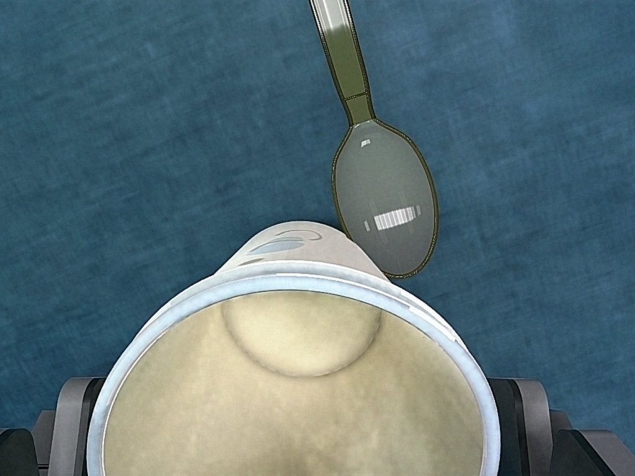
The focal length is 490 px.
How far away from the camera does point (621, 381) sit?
17.7cm

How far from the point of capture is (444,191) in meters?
0.160

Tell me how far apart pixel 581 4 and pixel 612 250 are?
79mm

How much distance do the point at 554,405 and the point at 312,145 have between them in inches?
5.12

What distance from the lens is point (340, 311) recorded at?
0.158 m

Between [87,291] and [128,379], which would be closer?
[128,379]

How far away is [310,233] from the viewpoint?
0.134m

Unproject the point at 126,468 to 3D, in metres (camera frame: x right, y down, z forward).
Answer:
(-0.036, 0.044, 0.092)

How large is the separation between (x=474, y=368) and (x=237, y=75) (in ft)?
0.372

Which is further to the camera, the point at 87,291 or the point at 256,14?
the point at 87,291

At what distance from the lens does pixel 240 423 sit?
0.135m

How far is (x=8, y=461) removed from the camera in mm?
73

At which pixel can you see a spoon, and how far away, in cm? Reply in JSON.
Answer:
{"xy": [405, 231], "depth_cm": 15.9}

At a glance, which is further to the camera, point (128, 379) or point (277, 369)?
point (277, 369)

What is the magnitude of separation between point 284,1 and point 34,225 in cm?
11.0

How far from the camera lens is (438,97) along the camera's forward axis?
15.2 cm

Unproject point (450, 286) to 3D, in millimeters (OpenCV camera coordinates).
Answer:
(46, 17, 168)

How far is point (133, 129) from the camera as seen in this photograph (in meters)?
0.155
